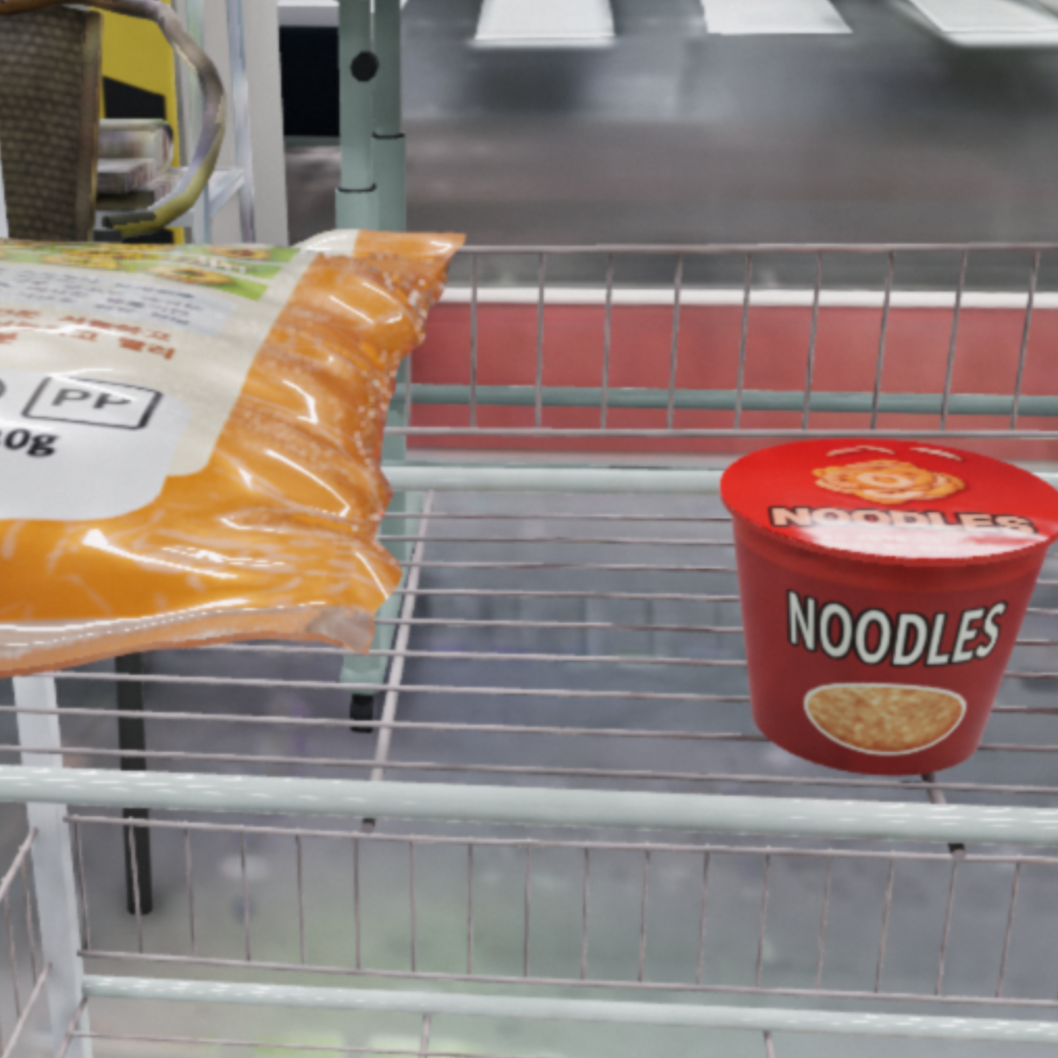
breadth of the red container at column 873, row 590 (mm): 75
